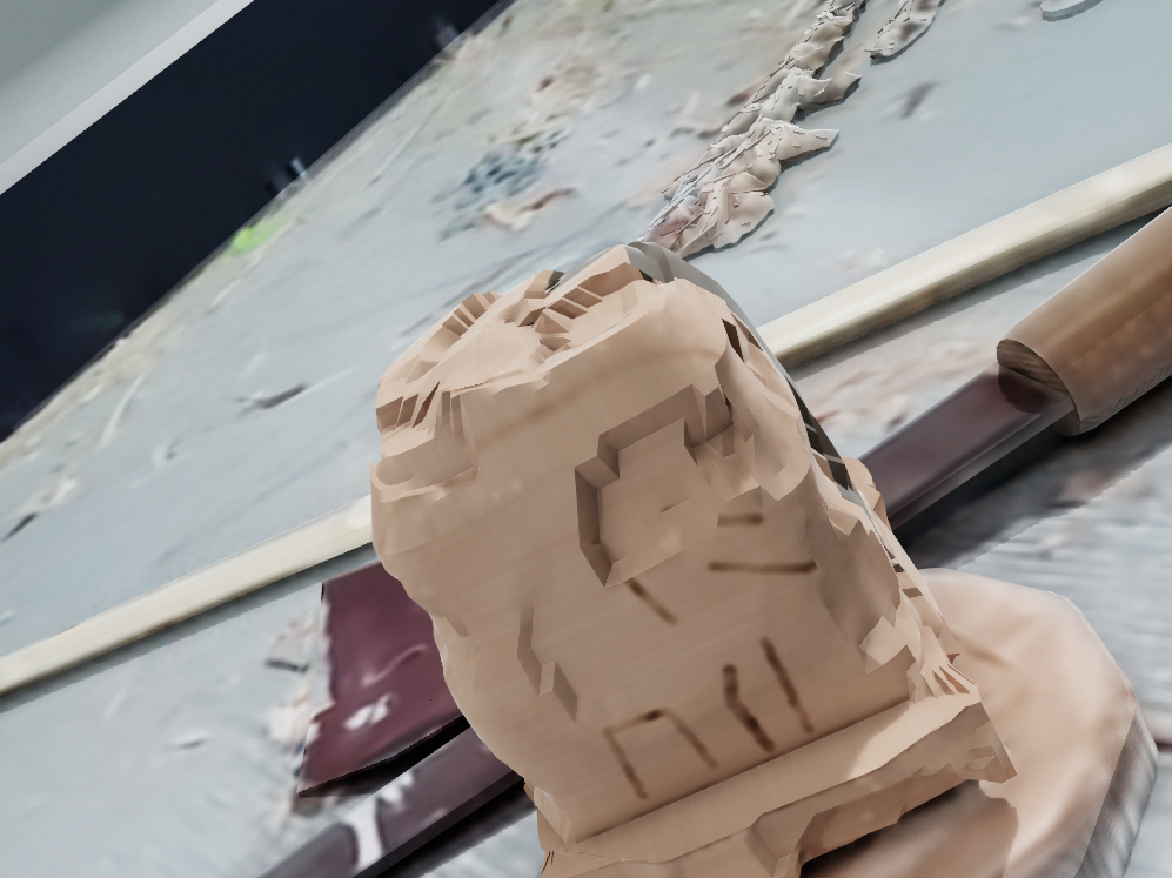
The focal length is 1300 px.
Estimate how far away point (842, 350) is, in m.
0.326
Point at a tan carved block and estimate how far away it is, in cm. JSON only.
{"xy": [623, 675], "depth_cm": 17.4}
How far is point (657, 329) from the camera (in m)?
0.158
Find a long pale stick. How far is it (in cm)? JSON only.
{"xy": [1012, 248], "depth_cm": 30.5}
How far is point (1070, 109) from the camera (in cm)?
35.8
